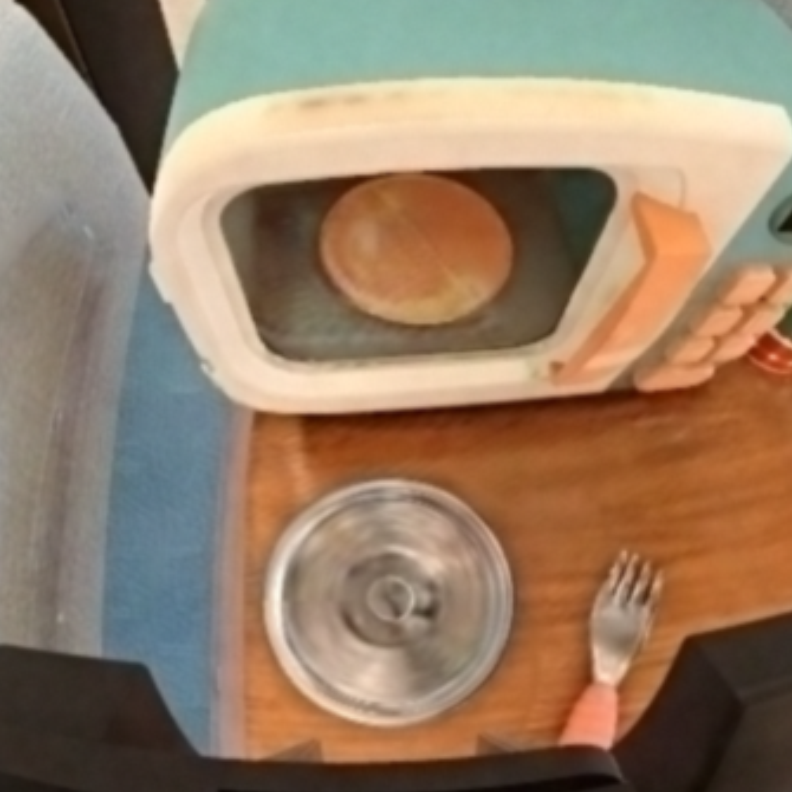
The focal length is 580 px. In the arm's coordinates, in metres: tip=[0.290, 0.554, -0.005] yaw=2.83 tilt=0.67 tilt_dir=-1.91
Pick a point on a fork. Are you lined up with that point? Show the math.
Fork: at (620, 618)
Going straight down, the gripper lands at: (392, 719)
Offset right in the image ≈ 0.092 m
Offset up in the image ≈ 0.031 m
Image right, in the arm's axes = (cos(yaw), sin(yaw)) = (cos(2.83), sin(2.83)) = (-0.952, 0.307)
Image up, in the arm's axes = (-sin(yaw), cos(yaw)) = (-0.307, -0.952)
Move = offset right × image right + offset up × image up = 0.092 × (-0.952, 0.307) + 0.031 × (-0.307, -0.952) = (-0.097, -0.001) m
Target = tip + move = (0.290, 0.554) + (-0.097, -0.001) = (0.193, 0.553) m
Length of the move = √((-0.097)² + (-0.001)²) = 0.097 m
Lined up (within 0.02 m)? 0.097 ≥ 0.02, so no
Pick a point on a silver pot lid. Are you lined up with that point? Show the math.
Silver pot lid: at (422, 604)
Going straight down, the gripper lands at: (392, 719)
Offset right in the image ≈ 0.013 m
Offset up in the image ≈ 0.044 m
Image right, in the arm's axes = (cos(yaw), sin(yaw)) = (cos(2.83), sin(2.83)) = (-0.952, 0.307)
Image up, in the arm's axes = (-sin(yaw), cos(yaw)) = (-0.307, -0.952)
Move = offset right × image right + offset up × image up = 0.013 × (-0.952, 0.307) + 0.044 × (-0.307, -0.952) = (-0.026, -0.038) m
Target = tip + move = (0.290, 0.554) + (-0.026, -0.038) = (0.264, 0.516) m
Length of the move = √((-0.026)² + (-0.038)²) = 0.046 m
Lined up (within 0.02 m)? 0.046 ≥ 0.02, so no
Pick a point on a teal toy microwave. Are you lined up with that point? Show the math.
Teal toy microwave: at (637, 121)
Going straight down, the gripper lands at: (392, 719)
Offset right in the image ≈ 0.052 m
Offset up in the image ≈ 0.126 m
Image right, in the arm's axes = (cos(yaw), sin(yaw)) = (cos(2.83), sin(2.83)) = (-0.952, 0.307)
Image up, in the arm's axes = (-sin(yaw), cos(yaw)) = (-0.307, -0.952)
Move = offset right × image right + offset up × image up = 0.052 × (-0.952, 0.307) + 0.126 × (-0.307, -0.952) = (-0.088, -0.104) m
Target = tip + move = (0.290, 0.554) + (-0.088, -0.104) = (0.202, 0.450) m
Length of the move = √((-0.088)² + (-0.104)²) = 0.136 m
Lined up (within 0.02 m)? 0.136 ≥ 0.02, so no
